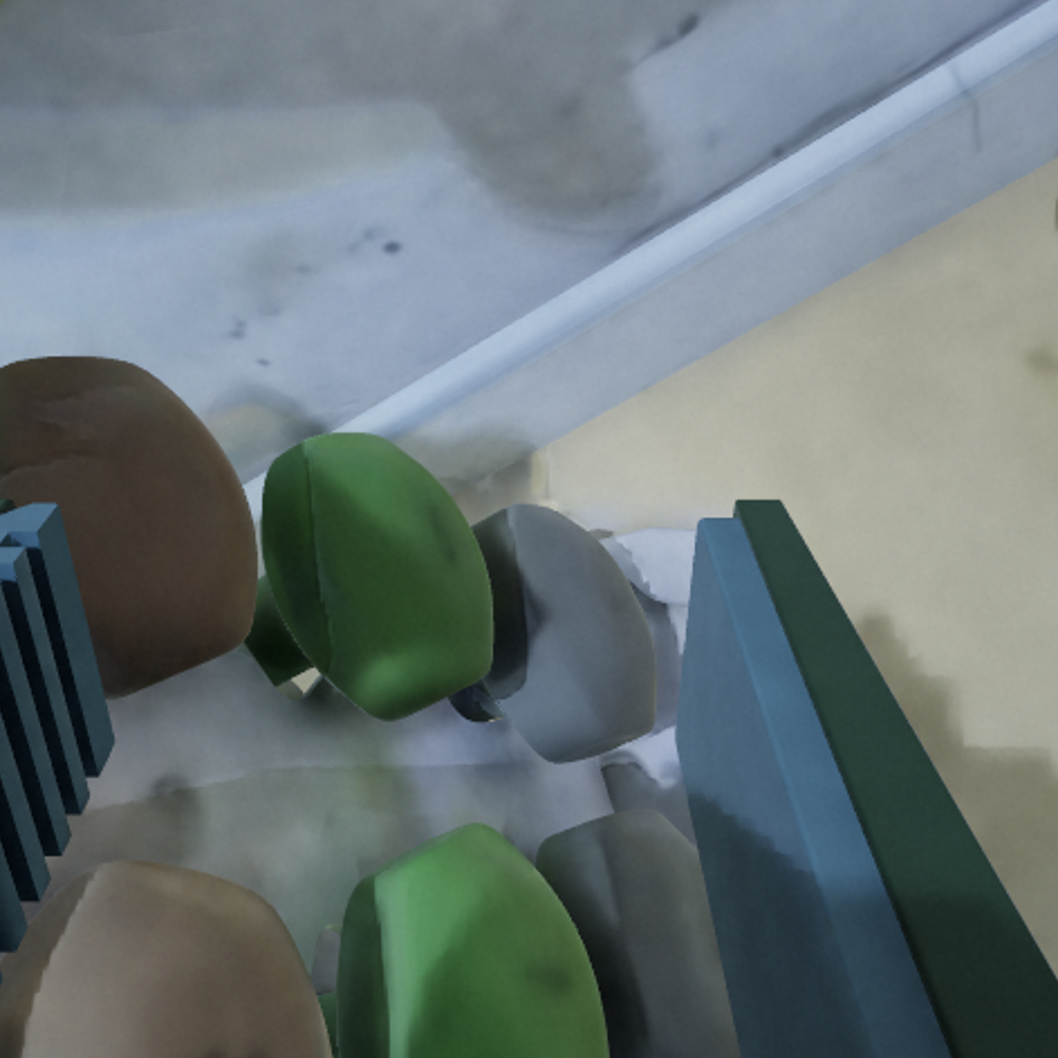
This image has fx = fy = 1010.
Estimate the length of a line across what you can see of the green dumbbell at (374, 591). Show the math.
Actual size ≈ 7.4 cm
Endpoints: (361, 710), (392, 444)
Apparent size = √((392 - 361)² + (710 - 444)²) = 268 px
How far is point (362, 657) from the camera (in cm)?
25.1
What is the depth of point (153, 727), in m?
0.22
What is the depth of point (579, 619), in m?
0.33
